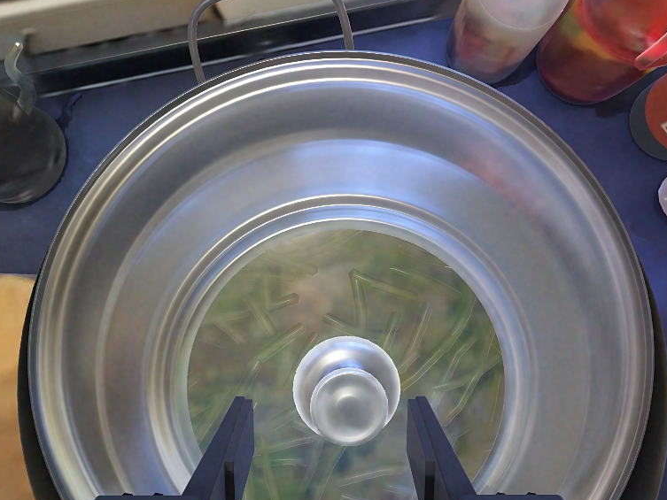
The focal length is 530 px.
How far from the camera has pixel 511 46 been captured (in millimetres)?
449

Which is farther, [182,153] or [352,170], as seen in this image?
[182,153]

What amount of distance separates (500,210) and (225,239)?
134mm

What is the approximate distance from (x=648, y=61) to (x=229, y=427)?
409 millimetres

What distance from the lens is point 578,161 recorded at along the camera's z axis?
11.46 inches

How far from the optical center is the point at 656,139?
50.4 centimetres

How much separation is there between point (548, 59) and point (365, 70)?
30.4 centimetres

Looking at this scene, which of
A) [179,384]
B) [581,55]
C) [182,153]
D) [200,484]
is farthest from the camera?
[581,55]

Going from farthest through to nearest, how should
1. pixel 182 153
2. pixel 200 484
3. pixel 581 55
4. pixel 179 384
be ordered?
pixel 581 55
pixel 182 153
pixel 179 384
pixel 200 484

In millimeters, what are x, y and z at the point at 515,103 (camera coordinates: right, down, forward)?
(99, -80, 289)

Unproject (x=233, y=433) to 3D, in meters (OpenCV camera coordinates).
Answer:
(-0.034, 0.062, 0.179)

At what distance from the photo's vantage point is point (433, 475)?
0.17 meters

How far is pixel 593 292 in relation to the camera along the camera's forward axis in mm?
287

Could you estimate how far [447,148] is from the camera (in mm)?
270

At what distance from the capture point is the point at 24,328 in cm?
29.1

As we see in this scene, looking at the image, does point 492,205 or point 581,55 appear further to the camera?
point 581,55

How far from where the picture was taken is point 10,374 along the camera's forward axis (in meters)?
0.46

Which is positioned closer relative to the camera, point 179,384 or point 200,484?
point 200,484

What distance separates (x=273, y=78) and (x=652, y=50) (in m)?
0.29

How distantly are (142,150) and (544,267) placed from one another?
22.0 centimetres

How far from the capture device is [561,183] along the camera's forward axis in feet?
0.97

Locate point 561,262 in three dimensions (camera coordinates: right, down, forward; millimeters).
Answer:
(115, 6, 269)

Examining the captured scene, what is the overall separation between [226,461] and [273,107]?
0.609ft
